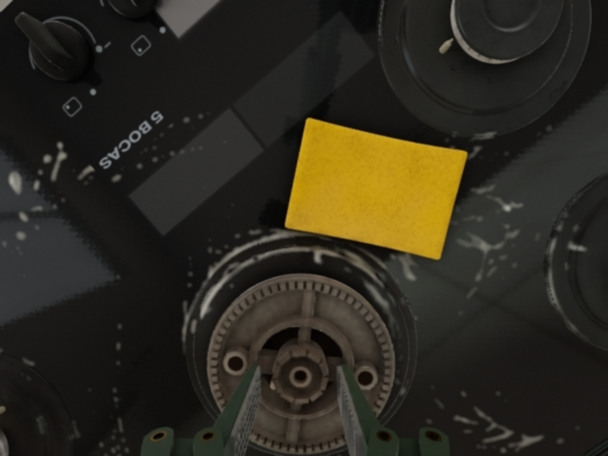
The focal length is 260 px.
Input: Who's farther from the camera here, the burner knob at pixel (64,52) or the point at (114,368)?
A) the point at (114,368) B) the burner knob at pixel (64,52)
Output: A) the point at (114,368)
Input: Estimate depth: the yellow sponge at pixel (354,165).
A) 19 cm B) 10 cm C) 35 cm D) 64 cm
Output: A) 19 cm
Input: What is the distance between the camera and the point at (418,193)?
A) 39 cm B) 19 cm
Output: B) 19 cm
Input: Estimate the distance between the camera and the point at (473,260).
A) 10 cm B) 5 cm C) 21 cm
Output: C) 21 cm
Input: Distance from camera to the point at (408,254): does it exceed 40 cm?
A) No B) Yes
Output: A) No
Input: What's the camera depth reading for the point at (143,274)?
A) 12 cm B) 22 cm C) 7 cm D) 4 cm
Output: B) 22 cm
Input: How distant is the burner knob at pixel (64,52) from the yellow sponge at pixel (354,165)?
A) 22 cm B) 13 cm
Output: A) 22 cm
